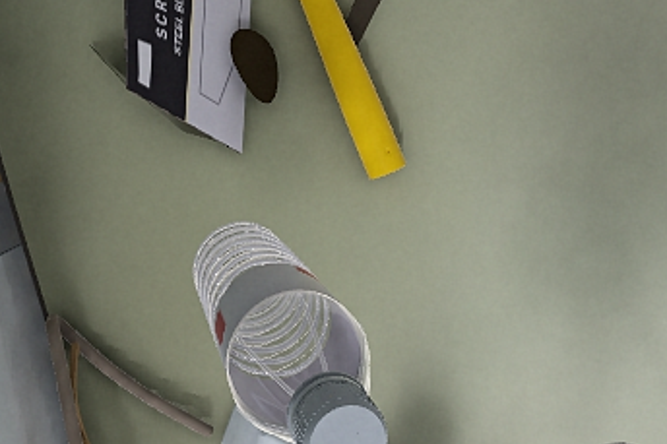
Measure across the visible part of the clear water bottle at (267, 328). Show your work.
Real size ≈ 5.7 cm
Edges: (221, 359), (326, 289)
Apparent size = √((326 − 221)² + (359 − 289)²) = 126 px
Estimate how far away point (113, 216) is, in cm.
41.0
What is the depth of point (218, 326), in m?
0.308
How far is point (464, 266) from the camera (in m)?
0.476
